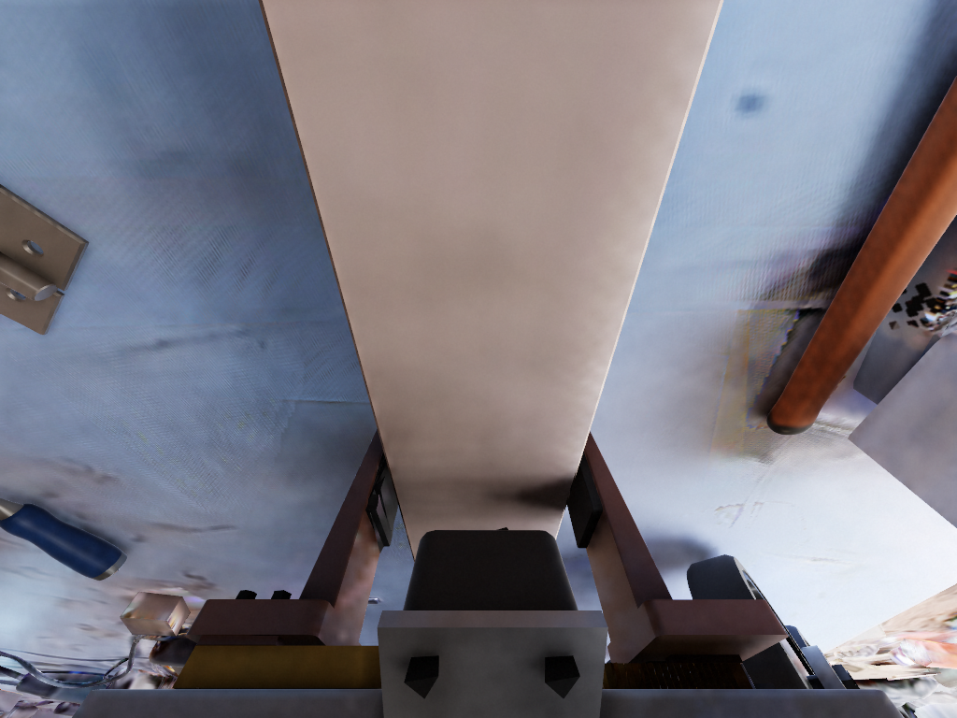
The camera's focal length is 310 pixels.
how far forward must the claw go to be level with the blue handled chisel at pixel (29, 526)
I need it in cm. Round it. 5 centimeters
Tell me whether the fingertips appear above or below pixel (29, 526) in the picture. above
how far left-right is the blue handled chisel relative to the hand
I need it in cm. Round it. 38 centimeters left
